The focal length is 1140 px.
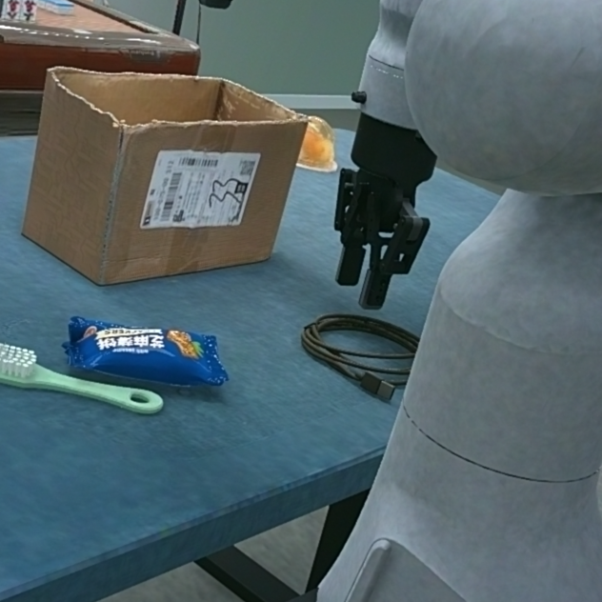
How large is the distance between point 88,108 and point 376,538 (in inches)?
21.56

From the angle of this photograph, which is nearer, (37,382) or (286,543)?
(37,382)

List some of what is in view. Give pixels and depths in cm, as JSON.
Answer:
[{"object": "mahjong tiles", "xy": [10, 7], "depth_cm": 205.5}, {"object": "cardboard box", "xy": [121, 137], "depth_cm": 98.1}, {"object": "blue snack packet", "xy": [117, 357], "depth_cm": 85.5}]

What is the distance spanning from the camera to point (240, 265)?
116.4 centimetres

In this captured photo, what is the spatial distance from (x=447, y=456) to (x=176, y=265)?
1.863 feet

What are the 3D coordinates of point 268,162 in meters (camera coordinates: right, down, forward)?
(-0.032, -0.136, 1.121)

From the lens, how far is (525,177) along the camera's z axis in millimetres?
464

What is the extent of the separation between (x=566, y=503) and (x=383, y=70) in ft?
1.589

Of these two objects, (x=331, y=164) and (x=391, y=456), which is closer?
(x=391, y=456)

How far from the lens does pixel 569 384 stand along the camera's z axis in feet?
1.778

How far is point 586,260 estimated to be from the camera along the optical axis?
556 mm

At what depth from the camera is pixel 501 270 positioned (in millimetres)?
556

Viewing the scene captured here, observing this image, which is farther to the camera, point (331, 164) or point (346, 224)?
point (331, 164)

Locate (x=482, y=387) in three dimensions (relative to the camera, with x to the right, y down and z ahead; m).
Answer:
(0.088, 0.042, 0.552)

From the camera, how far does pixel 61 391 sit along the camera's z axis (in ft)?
2.745

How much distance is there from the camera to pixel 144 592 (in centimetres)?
186.8

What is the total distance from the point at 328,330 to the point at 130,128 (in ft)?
0.838

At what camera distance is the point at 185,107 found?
1192mm
